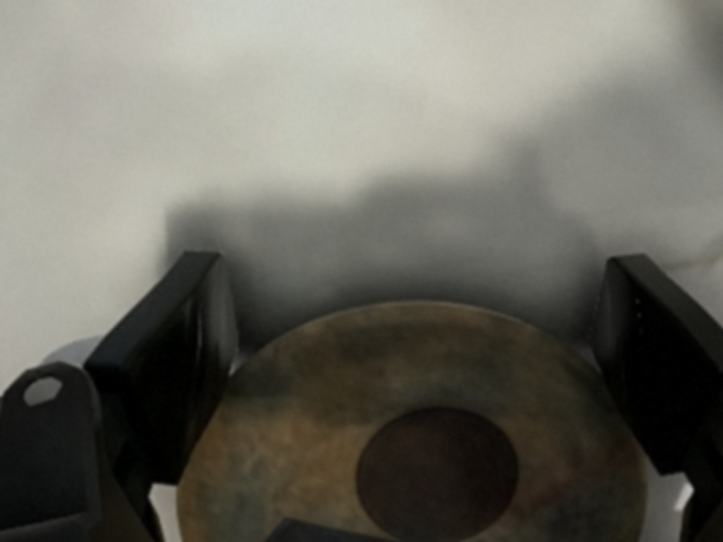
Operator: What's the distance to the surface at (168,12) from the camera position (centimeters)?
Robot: 8.9 centimeters
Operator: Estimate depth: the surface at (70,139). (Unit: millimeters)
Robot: 92 millimeters
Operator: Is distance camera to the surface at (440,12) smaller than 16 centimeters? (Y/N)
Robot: Y
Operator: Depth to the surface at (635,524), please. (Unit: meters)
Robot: 0.078 meters
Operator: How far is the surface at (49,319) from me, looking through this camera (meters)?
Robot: 0.094 meters
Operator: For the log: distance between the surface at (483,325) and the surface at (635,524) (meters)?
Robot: 0.058 meters
